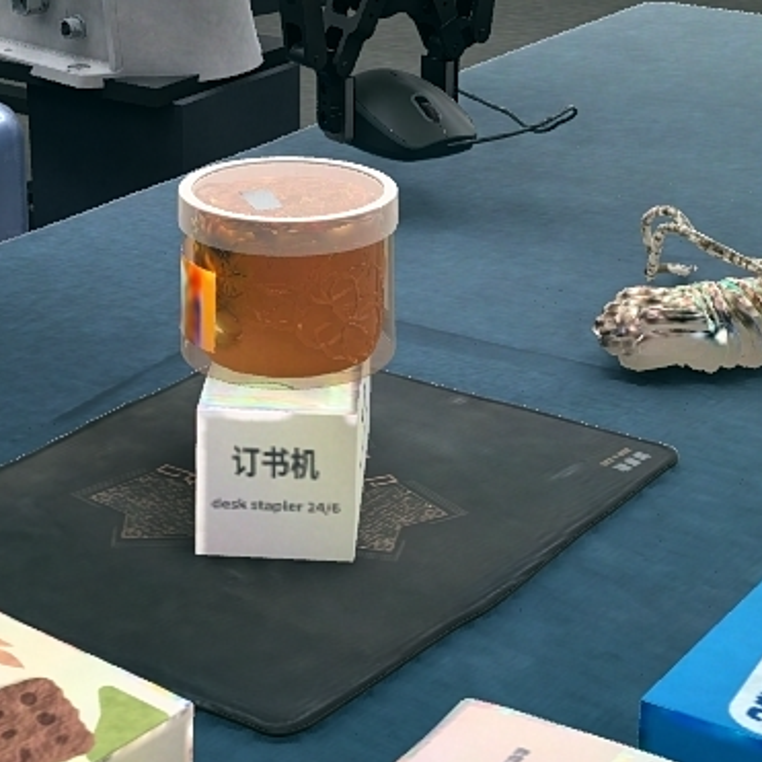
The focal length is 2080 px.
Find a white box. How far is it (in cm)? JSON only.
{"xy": [263, 475], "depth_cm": 76.2}
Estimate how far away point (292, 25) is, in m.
1.124
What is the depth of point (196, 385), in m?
0.933
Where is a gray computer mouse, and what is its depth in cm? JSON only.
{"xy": [391, 126], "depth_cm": 112.8}
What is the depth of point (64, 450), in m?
0.867
